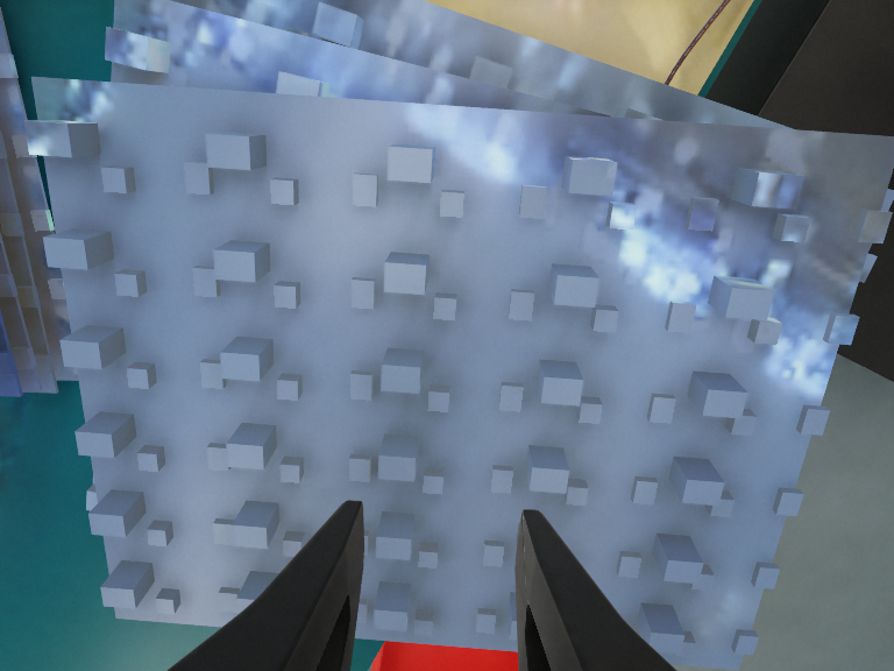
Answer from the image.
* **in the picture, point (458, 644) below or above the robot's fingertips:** below
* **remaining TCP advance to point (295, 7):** 9.3 cm
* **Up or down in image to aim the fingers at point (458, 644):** down
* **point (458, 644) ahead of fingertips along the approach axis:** 4.2 cm
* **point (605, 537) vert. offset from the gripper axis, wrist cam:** down: 4.9 cm
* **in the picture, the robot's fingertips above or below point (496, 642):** above
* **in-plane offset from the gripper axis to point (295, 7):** left: 3.9 cm / up: 8.1 cm
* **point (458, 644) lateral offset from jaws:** right: 0.3 cm
